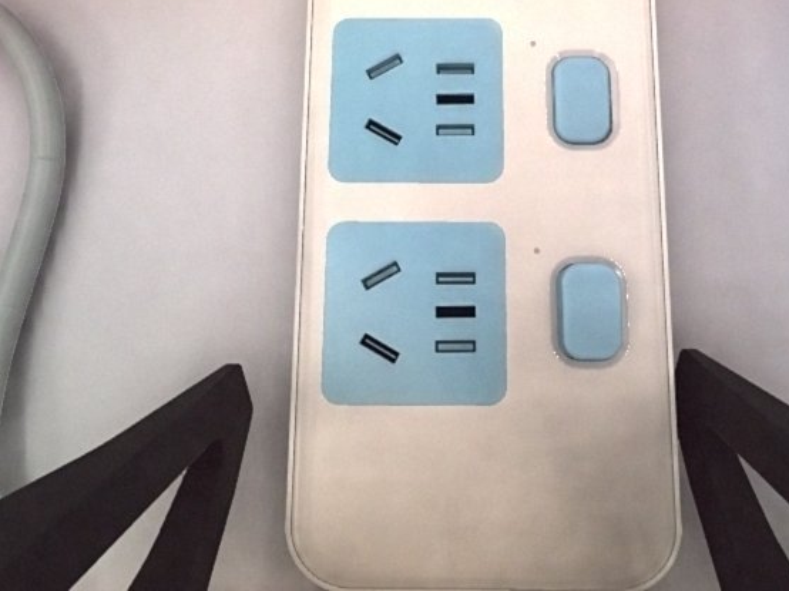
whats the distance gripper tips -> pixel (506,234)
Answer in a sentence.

The distance separating pixel (506,234) from the fingertips is 33 millimetres.

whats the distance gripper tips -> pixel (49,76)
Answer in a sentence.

The distance separating pixel (49,76) from the fingertips is 122 millimetres.

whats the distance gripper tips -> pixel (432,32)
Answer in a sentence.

The distance separating pixel (432,32) from the fingertips is 71 millimetres.

